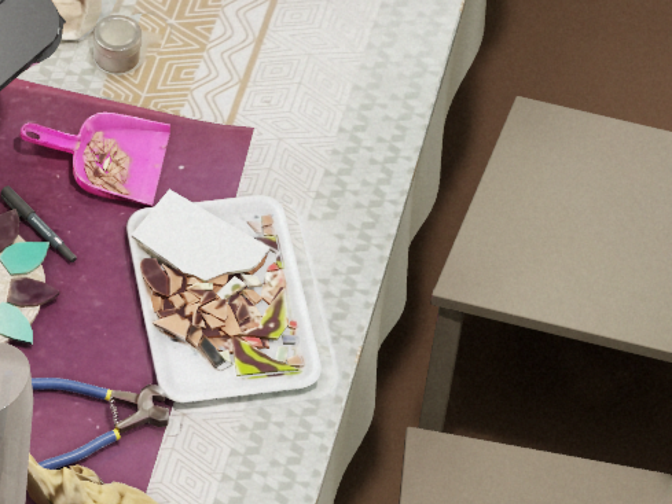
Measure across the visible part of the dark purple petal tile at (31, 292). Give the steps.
Actual span ≈ 6.1 cm
Opposite edges: (8, 292), (58, 292)
Span in pixels = 58 − 8 = 50 px
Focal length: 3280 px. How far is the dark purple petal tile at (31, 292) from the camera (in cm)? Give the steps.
Depth = focal length × actual span ÷ span in pixels = 3280 × 6.1 ÷ 50 = 400.2 cm
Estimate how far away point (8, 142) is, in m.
4.163
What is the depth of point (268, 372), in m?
3.967
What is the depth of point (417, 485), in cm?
426.6
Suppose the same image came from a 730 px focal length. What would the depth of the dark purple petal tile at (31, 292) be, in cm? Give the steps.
Depth = focal length × actual span ÷ span in pixels = 730 × 6.1 ÷ 50 = 89.1 cm
